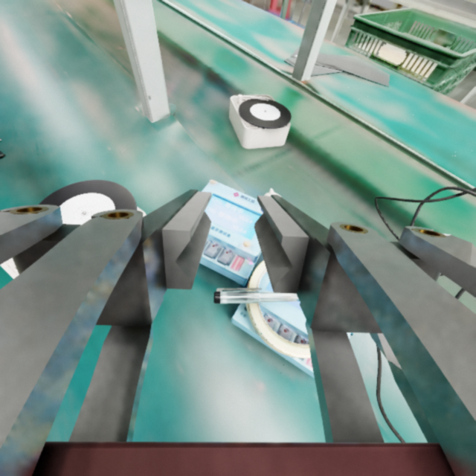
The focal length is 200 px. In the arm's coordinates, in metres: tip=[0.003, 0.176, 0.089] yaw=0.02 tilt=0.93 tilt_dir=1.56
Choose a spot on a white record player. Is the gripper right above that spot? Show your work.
White record player: pixel (258, 112)
Going straight down, the gripper lands at: (223, 289)
Gap right in the image ≈ 0.049 m
Gap up in the image ≈ 0.339 m
Image right, in the arm's axes = (cos(yaw), sin(yaw)) = (cos(0.02), sin(0.02)) = (1.000, 0.020)
Image up, in the arm's axes = (-sin(yaw), cos(yaw)) = (-0.020, 1.000)
Move = gap right × image right + gap up × image up = 0.049 × (1.000, 0.020) + 0.339 × (-0.020, 1.000) = (0.042, 0.340) m
Goal = tip + move = (0.003, 0.176) + (0.042, 0.340) = (0.045, 0.516) m
Length of the move = √(0.042² + 0.340²) = 0.343 m
Lined up (within 0.02 m)? 0.343 ≥ 0.02, so no
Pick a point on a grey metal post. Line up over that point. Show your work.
Grey metal post: pixel (150, 91)
Going straight down, the gripper lands at: (223, 289)
Gap right in the image ≈ -0.148 m
Gap up in the image ≈ 0.331 m
Image right, in the arm's axes = (cos(yaw), sin(yaw)) = (cos(0.02), sin(0.02)) = (1.000, 0.020)
Image up, in the arm's axes = (-sin(yaw), cos(yaw)) = (-0.020, 1.000)
Move = gap right × image right + gap up × image up = -0.148 × (1.000, 0.020) + 0.331 × (-0.020, 1.000) = (-0.155, 0.328) m
Goal = tip + move = (0.003, 0.176) + (-0.155, 0.328) = (-0.152, 0.504) m
Length of the move = √((-0.155)² + 0.328²) = 0.363 m
Lined up already (within 0.02 m)? 0.363 ≥ 0.02, so no
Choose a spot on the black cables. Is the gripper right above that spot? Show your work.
Black cables: pixel (413, 222)
Going straight down, the gripper lands at: (223, 289)
Gap right in the image ≈ 0.203 m
Gap up in the image ≈ 0.061 m
Image right, in the arm's axes = (cos(yaw), sin(yaw)) = (cos(0.02), sin(0.02)) = (1.000, 0.020)
Image up, in the arm's axes = (-sin(yaw), cos(yaw)) = (-0.020, 1.000)
Move = gap right × image right + gap up × image up = 0.203 × (1.000, 0.020) + 0.061 × (-0.020, 1.000) = (0.202, 0.065) m
Goal = tip + move = (0.003, 0.176) + (0.202, 0.065) = (0.205, 0.241) m
Length of the move = √(0.202² + 0.065²) = 0.212 m
Lined up (within 0.02 m)? 0.212 ≥ 0.02, so no
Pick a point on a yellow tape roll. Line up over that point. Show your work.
Yellow tape roll: pixel (269, 332)
Going straight down, the gripper lands at: (223, 289)
Gap right in the image ≈ 0.039 m
Gap up in the image ≈ -0.053 m
Image right, in the arm's axes = (cos(yaw), sin(yaw)) = (cos(0.02), sin(0.02)) = (1.000, 0.020)
Image up, in the arm's axes = (-sin(yaw), cos(yaw)) = (-0.020, 1.000)
Move = gap right × image right + gap up × image up = 0.039 × (1.000, 0.020) + (-0.053) × (-0.020, 1.000) = (0.040, -0.052) m
Goal = tip + move = (0.003, 0.176) + (0.040, -0.052) = (0.043, 0.124) m
Length of the move = √(0.040² + (-0.052)²) = 0.066 m
Lined up already (within 0.02 m)? 0.066 ≥ 0.02, so no
